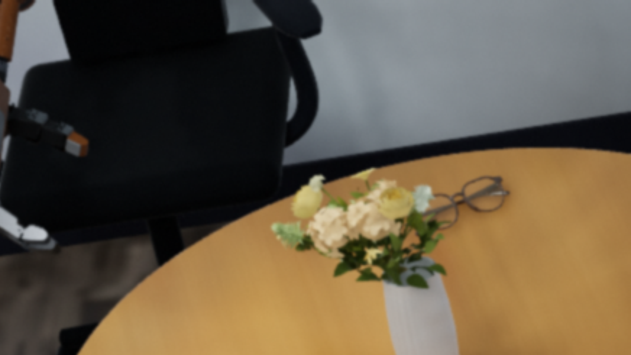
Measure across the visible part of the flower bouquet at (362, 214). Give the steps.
Actual size: about 12.4 cm
Edges: (356, 270), (367, 169)
Apparent size = sqrt((367 - 356)^2 + (270 - 169)^2) = 102 px
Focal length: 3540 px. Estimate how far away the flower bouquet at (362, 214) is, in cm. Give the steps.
Distance = focal length * actual size / apparent size = 3540 * 12.4 / 102 = 430.4 cm
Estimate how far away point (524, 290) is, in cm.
460.4
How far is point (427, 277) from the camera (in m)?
4.326
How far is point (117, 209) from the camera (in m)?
5.606
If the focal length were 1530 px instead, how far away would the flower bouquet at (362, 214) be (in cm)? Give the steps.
Distance = focal length * actual size / apparent size = 1530 * 12.4 / 102 = 186.0 cm
